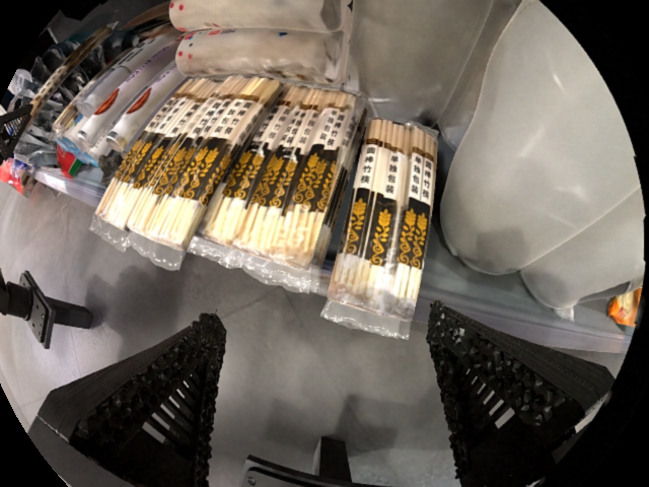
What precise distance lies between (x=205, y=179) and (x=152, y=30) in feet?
1.697

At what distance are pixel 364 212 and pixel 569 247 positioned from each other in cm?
24.0

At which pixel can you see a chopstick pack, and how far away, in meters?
(178,192), 0.185 meters

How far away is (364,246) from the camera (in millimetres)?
211

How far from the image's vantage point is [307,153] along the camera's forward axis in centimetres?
22.3

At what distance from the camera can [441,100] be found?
0.255 metres

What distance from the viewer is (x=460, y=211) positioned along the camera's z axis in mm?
207

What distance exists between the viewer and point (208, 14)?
17.5cm

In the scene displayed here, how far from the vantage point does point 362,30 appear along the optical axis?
0.199 meters

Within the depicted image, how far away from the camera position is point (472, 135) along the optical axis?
16.5cm

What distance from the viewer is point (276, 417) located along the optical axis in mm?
335

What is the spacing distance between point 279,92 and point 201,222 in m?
0.181

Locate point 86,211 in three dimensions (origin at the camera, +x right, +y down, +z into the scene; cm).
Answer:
(-72.4, -9.7, 48.4)

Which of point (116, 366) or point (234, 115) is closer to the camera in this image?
point (116, 366)

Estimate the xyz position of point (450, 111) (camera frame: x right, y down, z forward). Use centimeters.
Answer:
(18.1, -19.0, 28.1)

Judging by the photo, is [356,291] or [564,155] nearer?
[564,155]

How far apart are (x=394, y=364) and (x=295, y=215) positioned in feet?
1.044

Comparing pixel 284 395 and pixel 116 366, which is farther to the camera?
pixel 284 395
